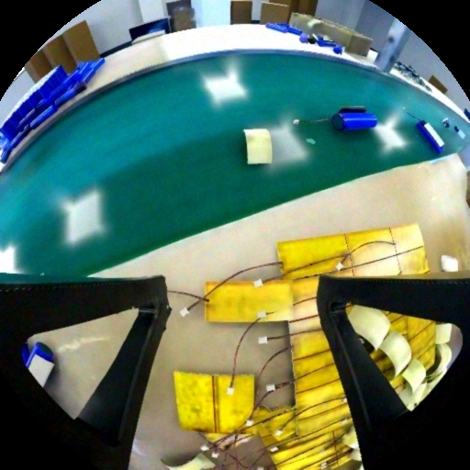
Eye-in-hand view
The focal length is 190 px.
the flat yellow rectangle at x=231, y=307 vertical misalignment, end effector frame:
0.8 inches down.
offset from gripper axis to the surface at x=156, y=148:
2.8 inches to the left, 3.3 inches up.
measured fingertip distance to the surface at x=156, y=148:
5.6 inches.
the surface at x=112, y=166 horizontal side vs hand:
Left.
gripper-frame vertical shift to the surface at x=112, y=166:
2.8 inches up.
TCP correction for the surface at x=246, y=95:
0.4 inches to the right, 6.1 inches up.
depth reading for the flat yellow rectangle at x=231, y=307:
3.7 inches.
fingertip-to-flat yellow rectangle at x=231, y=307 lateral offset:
0.2 inches to the left.
